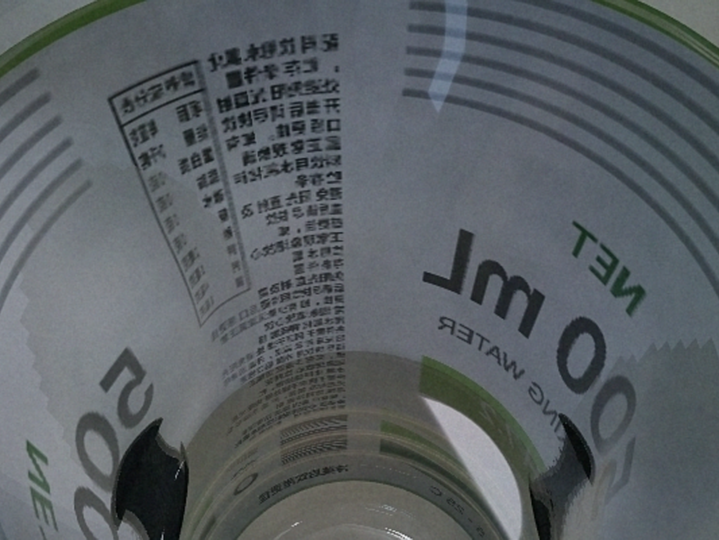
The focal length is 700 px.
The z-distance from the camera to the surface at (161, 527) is 100 millimeters.
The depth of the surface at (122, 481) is 84 millimeters.
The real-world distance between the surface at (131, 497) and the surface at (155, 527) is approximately 13 millimeters.
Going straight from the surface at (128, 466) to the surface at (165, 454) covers 14 millimeters.
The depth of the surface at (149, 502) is 94 millimeters.
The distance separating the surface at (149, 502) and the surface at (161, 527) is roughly 8 millimeters.
